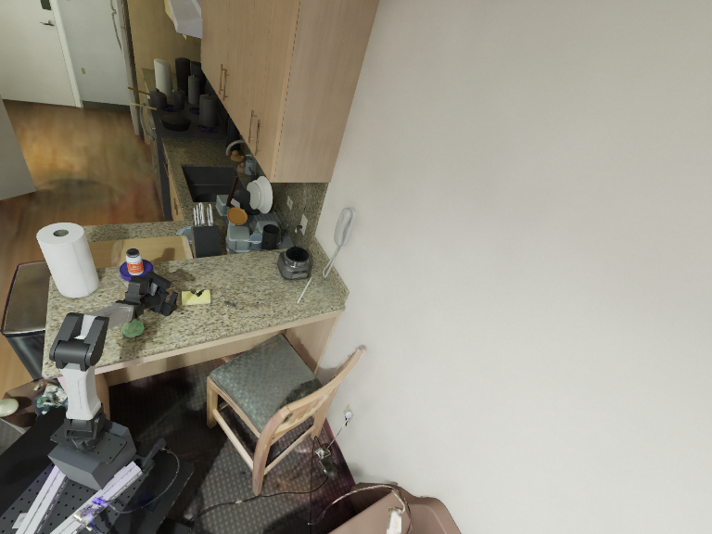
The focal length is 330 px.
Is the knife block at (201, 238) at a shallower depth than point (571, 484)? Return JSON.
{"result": false}
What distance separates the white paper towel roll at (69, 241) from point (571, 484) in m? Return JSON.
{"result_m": 1.77}
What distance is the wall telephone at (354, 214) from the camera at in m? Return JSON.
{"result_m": 1.52}
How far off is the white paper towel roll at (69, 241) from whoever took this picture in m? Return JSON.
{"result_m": 1.19}
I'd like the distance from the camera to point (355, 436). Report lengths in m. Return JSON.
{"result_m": 1.85}
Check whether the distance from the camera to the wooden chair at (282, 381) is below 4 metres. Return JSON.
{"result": true}
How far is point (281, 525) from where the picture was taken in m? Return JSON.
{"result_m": 1.77}
